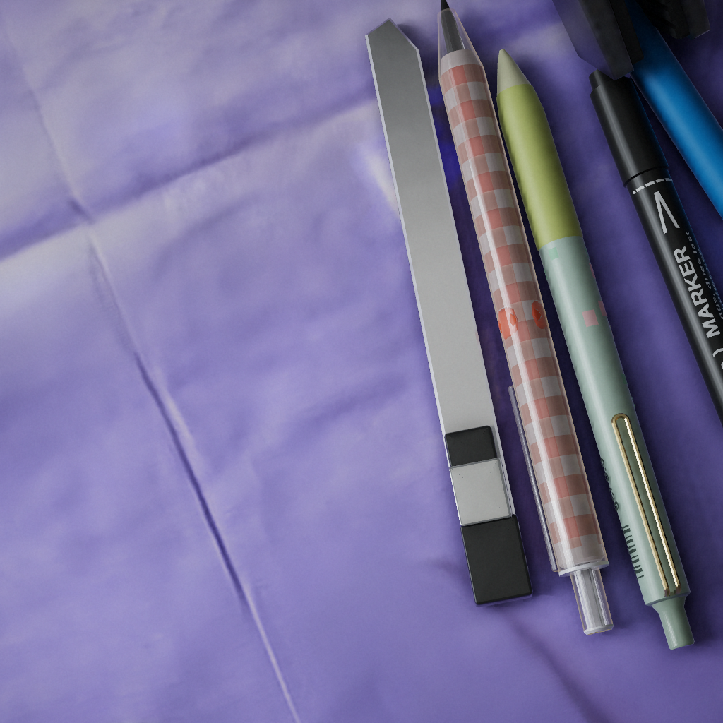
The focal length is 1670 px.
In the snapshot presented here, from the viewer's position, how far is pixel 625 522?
13.35 inches

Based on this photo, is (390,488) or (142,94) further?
(142,94)

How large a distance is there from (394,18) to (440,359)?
0.08 meters

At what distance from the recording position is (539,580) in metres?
0.34

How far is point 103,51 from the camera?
1.242ft

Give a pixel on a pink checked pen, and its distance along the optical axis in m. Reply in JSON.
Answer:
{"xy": [537, 353], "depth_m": 0.346}

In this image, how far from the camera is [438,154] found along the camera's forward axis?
0.36 m

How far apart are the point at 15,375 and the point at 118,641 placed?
0.06 metres

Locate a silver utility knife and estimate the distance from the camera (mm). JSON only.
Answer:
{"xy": [431, 212], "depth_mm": 359}

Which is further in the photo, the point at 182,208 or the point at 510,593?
the point at 182,208

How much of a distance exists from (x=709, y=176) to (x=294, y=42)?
0.10 meters

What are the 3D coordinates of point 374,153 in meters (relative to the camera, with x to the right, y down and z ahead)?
(0.003, -0.046, 0.368)

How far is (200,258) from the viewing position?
0.36m

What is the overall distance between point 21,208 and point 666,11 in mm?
146

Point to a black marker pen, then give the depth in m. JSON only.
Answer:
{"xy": [644, 175], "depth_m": 0.353}

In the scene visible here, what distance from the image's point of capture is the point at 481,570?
33.9 cm

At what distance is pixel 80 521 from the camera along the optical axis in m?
0.35

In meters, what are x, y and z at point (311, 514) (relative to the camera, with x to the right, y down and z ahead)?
(-0.010, 0.032, 0.350)

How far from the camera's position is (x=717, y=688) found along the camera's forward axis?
13.25 inches
